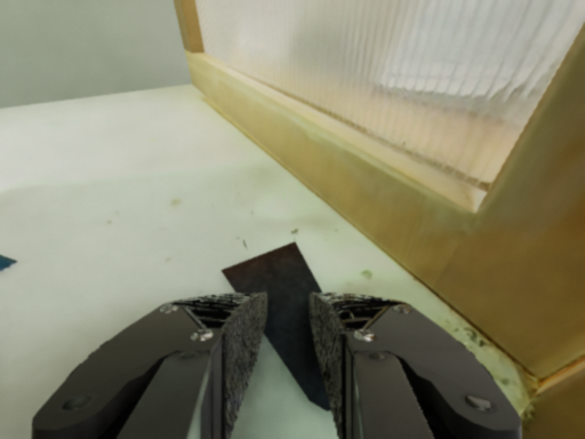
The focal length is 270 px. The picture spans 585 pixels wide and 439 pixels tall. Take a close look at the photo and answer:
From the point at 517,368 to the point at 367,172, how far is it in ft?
0.369

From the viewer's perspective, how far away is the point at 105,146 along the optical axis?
0.903ft

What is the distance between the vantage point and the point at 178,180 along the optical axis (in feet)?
0.742

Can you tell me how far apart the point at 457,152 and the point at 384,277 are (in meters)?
0.073

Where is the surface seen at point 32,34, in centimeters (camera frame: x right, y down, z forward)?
(-33.9, -24.1, 34.6)

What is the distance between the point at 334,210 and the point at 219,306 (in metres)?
0.129

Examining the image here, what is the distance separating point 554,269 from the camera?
0.297ft

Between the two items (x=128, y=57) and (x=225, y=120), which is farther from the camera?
(x=128, y=57)

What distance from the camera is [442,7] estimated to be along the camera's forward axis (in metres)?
0.110

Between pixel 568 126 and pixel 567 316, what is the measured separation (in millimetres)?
64

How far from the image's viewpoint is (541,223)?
0.090m

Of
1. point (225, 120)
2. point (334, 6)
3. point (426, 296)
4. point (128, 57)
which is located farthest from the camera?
point (128, 57)

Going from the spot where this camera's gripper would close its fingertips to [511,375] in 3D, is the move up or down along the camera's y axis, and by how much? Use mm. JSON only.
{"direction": "down", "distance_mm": 24}

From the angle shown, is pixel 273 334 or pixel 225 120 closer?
pixel 273 334

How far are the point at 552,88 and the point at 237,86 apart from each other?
27.3 cm

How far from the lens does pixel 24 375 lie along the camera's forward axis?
110mm

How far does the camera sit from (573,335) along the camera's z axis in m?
0.092

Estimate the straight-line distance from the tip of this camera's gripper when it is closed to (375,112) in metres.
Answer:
0.121

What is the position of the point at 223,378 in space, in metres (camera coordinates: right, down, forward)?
(-0.016, 0.036, 0.060)

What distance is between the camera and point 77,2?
350mm

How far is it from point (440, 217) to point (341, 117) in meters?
0.102

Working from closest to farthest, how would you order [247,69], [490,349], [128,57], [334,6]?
[490,349] < [334,6] < [247,69] < [128,57]

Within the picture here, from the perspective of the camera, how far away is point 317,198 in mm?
206

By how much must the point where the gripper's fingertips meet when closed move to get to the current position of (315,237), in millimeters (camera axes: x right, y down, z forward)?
(17, -30, 43)

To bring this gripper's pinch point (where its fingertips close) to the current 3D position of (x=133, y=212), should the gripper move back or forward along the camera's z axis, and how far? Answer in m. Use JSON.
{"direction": "forward", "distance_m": 0.063}

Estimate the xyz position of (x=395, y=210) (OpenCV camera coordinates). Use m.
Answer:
(0.057, -0.005, 0.145)

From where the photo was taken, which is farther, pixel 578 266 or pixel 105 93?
pixel 105 93
